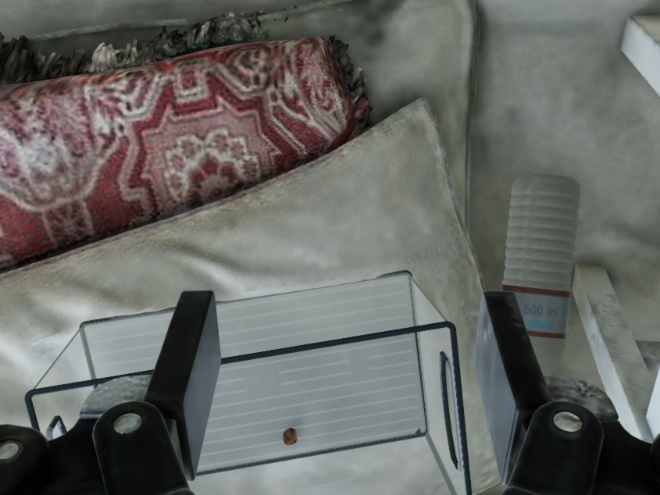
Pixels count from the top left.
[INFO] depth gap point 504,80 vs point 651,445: 0.51 m
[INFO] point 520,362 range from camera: 0.14 m
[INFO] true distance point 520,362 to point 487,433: 0.52 m
